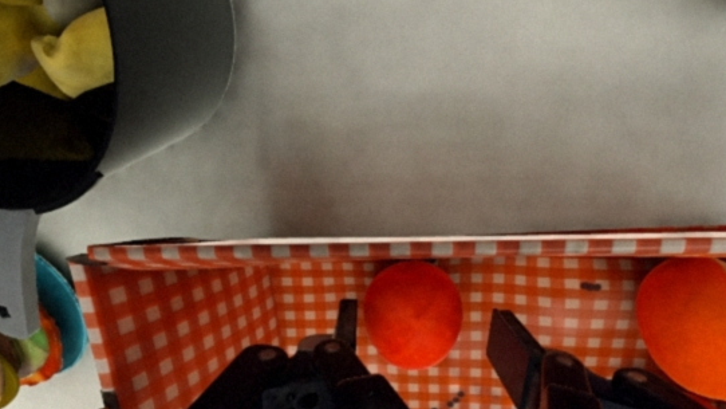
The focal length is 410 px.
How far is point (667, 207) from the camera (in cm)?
18.2
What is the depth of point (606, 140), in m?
0.175
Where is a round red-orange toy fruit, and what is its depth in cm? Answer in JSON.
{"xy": [405, 309], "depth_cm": 15.7}
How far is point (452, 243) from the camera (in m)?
0.102
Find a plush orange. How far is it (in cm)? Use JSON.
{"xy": [686, 309], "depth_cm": 14.1}
